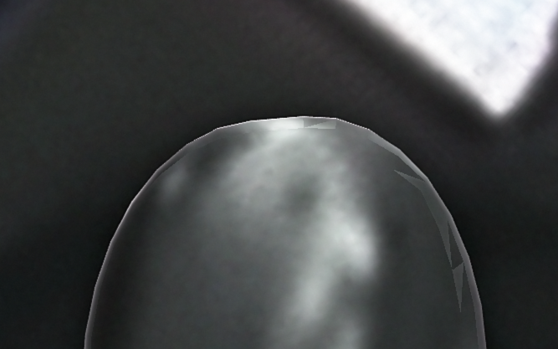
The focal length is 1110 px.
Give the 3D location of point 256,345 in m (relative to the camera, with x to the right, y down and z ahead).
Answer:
(-0.003, 0.023, 0.153)

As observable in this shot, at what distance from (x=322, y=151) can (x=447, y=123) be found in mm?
30

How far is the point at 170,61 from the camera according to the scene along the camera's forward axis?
18.4 cm

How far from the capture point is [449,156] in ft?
0.596

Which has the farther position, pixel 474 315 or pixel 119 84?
pixel 119 84

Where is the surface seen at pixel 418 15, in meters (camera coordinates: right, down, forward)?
(0.023, -0.027, 0.185)

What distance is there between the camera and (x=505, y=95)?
0.183 m

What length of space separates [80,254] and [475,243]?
0.064 metres

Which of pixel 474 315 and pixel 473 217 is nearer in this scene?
pixel 474 315

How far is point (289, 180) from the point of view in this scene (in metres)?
0.160

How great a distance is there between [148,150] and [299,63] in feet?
0.094

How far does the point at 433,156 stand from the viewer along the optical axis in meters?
0.182

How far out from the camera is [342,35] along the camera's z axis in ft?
0.606

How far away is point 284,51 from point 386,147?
0.029 meters

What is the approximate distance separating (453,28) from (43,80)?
69 millimetres

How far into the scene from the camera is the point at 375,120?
0.599 ft

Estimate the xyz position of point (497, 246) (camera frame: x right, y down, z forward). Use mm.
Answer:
(35, 12, 180)

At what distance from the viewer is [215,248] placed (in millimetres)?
157

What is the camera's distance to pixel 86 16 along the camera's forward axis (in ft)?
0.607

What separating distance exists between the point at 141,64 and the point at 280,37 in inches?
0.92
